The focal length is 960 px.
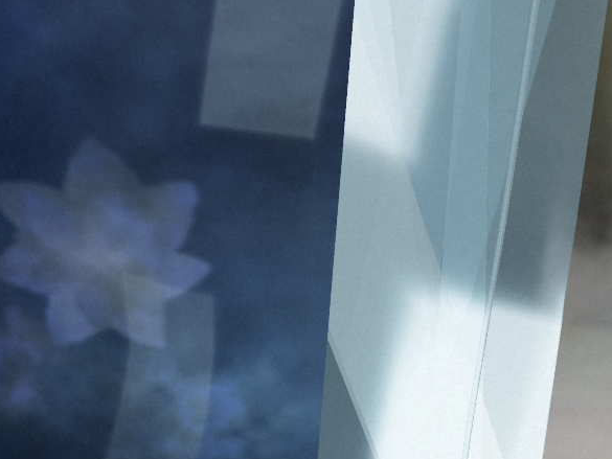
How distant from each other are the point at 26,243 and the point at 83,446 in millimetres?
25

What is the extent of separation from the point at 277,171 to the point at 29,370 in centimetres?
3.4

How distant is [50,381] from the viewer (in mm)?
98

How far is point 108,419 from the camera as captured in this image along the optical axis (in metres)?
0.101

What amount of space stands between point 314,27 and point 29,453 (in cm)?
5.5

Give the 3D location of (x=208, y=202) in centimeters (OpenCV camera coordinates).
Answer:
(-0.9, -0.2, 8.8)

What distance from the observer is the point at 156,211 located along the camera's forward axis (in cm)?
8.8

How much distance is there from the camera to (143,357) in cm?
9.7

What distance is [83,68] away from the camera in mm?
81

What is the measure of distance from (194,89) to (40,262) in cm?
2.3

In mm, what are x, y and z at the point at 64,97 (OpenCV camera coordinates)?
(-21, -11, 83)

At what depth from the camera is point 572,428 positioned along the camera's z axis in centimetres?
13.5

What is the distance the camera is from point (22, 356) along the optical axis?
96 mm

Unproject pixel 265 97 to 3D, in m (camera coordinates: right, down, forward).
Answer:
(-0.004, -0.011, 0.083)

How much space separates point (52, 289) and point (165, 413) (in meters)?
0.018

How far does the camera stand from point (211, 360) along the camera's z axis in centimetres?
9.7

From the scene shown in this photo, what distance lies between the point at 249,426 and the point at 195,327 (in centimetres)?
1.4

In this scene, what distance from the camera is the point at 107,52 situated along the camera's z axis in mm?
81
